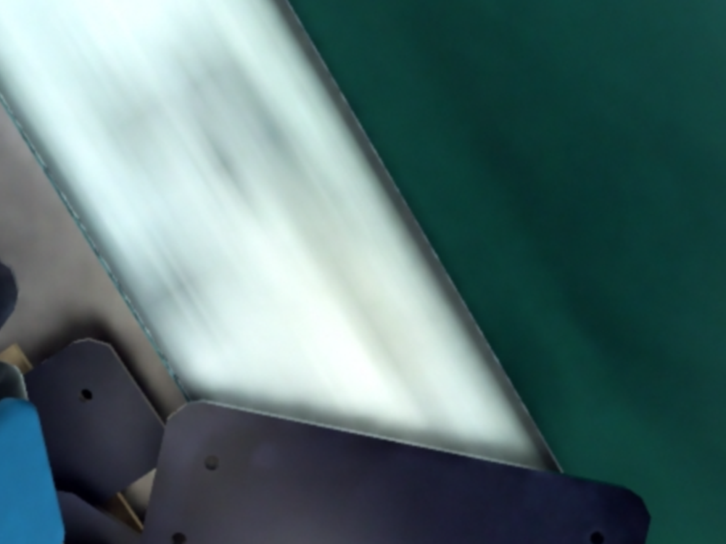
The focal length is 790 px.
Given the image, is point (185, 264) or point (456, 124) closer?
point (185, 264)

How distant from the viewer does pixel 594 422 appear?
174mm

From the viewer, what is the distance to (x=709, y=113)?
0.174 meters

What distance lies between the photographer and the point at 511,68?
6.55 inches

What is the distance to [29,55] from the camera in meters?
0.125

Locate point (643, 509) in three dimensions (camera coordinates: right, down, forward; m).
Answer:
(0.048, 0.041, 0.140)

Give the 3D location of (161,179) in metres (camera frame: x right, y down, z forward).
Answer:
(-0.033, -0.015, 0.129)

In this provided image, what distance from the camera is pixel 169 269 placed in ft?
0.427

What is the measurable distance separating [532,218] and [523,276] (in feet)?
0.040

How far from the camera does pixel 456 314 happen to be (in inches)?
5.43

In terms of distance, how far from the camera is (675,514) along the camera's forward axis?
17.8 cm

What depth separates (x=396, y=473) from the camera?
5.25 inches

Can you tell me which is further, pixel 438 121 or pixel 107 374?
pixel 438 121

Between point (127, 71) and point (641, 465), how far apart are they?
0.435 feet

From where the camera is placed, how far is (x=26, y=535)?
9.1cm

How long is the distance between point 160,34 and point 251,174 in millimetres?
27

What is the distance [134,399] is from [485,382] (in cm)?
6.4

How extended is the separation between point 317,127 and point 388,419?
51mm

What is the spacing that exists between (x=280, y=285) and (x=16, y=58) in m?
0.057

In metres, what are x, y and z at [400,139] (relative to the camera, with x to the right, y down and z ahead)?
(0.008, -0.027, 0.164)
